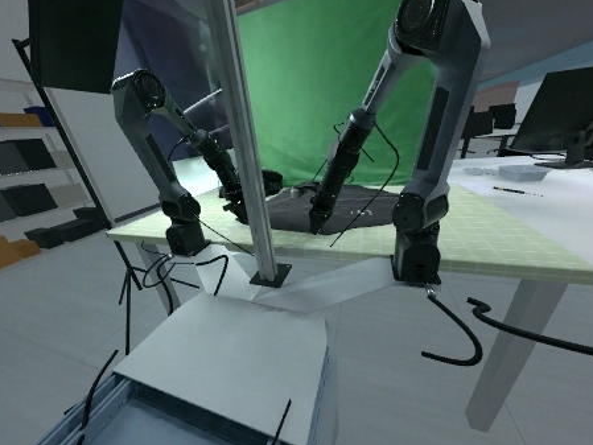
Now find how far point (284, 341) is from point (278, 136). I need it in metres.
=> 1.069
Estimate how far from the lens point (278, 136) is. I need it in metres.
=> 1.163
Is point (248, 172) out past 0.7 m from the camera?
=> no
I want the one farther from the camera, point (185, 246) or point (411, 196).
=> point (185, 246)
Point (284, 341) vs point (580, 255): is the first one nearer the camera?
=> yes
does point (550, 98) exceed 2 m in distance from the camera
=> no
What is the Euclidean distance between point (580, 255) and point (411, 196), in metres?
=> 0.406
